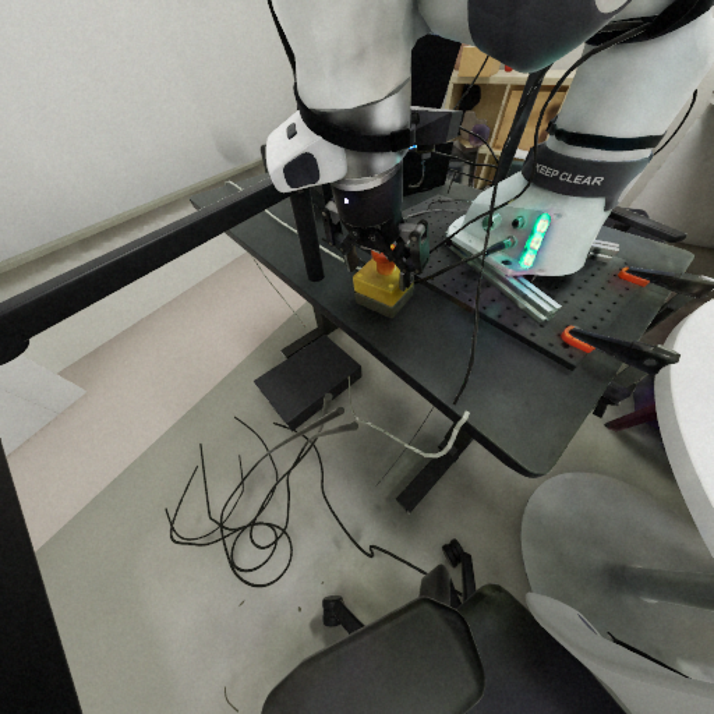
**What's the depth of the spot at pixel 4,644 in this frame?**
about 6.3 cm

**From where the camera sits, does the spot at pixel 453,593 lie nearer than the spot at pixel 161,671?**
yep

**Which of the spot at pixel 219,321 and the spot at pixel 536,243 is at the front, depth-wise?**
the spot at pixel 536,243

